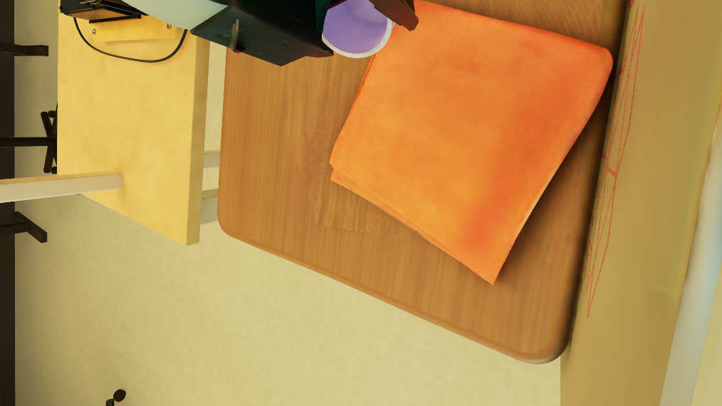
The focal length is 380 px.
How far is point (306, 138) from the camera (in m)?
0.334
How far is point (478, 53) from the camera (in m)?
0.237
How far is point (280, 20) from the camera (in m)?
0.146
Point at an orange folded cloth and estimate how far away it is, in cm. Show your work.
Pixel: (463, 114)
Edges: (402, 222), (517, 23)
Apparent span = √((517 - 402)² + (222 - 23)²) = 230 px
True span ≈ 14.8 cm
Depth = focal length × true span / apparent span = 380 × 14.8 / 230 = 24.5 cm
